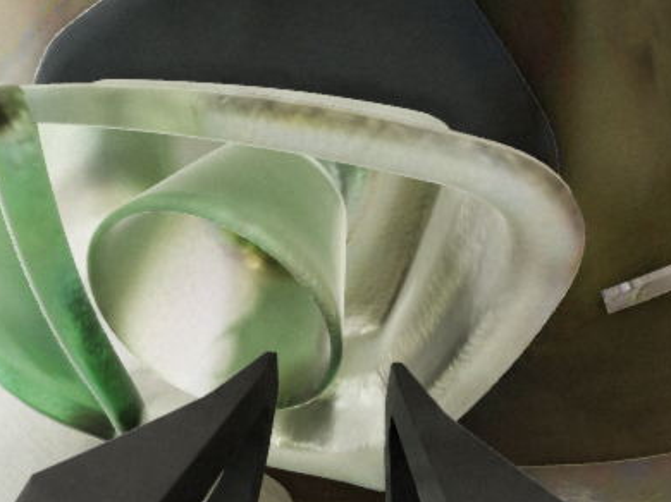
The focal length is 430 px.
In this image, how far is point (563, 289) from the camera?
0.075 meters

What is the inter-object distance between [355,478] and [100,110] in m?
0.162

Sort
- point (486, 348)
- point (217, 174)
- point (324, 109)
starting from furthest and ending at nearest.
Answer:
point (217, 174) > point (486, 348) > point (324, 109)

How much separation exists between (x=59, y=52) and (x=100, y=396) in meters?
0.145

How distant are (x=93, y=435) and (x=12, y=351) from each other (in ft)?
0.157

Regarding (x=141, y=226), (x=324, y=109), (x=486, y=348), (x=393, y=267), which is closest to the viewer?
(x=324, y=109)

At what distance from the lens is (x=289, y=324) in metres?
0.159

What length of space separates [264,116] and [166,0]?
4.16 inches

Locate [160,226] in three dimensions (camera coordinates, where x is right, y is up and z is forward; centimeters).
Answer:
(-6.4, 0.9, 14.9)

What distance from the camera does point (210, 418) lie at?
0.223 ft

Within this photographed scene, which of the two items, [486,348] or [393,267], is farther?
[393,267]

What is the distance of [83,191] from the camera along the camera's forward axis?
0.177 meters

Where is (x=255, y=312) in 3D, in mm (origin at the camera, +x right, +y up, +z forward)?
(-32, -24, 168)

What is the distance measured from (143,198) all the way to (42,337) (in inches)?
2.93

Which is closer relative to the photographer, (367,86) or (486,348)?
(486,348)

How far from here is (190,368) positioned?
0.144 meters

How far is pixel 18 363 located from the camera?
0.142 m

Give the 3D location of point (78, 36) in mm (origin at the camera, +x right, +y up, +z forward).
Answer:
(-109, 91, 146)

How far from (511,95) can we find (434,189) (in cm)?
4.2

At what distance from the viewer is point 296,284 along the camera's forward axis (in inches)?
6.89

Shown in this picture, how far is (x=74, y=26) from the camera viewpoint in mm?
144

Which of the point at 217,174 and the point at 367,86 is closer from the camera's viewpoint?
the point at 217,174

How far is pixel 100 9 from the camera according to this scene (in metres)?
0.138
